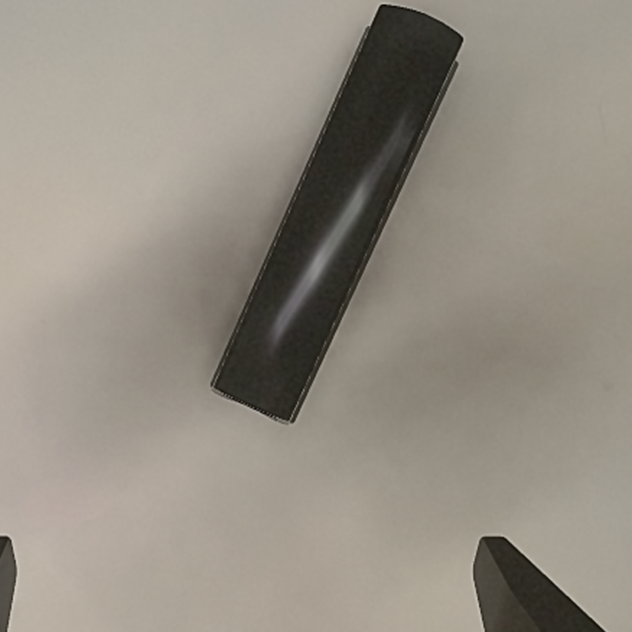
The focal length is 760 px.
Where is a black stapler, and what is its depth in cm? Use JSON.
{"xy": [302, 248], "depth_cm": 25.8}
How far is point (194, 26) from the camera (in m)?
0.306
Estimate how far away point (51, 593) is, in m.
0.325
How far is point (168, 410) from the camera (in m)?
0.315
